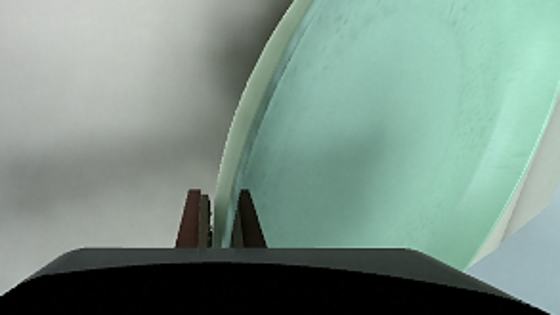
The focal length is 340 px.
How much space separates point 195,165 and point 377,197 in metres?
0.08

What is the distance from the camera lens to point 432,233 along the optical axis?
0.698 ft

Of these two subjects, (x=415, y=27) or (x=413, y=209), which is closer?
(x=415, y=27)

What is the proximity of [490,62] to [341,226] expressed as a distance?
108 mm

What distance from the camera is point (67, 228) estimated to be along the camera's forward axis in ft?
0.37

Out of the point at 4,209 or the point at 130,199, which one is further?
the point at 130,199

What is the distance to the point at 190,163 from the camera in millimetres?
140

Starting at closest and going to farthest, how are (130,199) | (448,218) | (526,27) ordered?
(130,199), (526,27), (448,218)

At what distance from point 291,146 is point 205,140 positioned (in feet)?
0.15

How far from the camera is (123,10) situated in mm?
99

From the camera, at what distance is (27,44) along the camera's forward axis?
0.08 metres

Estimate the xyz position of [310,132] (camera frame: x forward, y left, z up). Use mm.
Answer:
(118, -9, 9)

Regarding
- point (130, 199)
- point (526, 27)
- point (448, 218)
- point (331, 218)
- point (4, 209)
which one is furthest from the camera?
point (448, 218)

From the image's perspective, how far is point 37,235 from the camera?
0.11 metres

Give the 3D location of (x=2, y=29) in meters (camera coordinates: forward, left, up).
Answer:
(0.078, 0.078, 0.036)

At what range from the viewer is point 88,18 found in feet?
0.30

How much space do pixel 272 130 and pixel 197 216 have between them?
0.04 m

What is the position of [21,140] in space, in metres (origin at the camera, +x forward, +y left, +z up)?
(0.092, 0.082, 0.005)

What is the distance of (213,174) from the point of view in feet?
0.50

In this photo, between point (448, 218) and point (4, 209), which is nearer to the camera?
point (4, 209)

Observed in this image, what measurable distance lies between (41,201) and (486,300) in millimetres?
124

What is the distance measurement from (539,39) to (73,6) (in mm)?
197

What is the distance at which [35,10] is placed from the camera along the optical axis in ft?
0.27
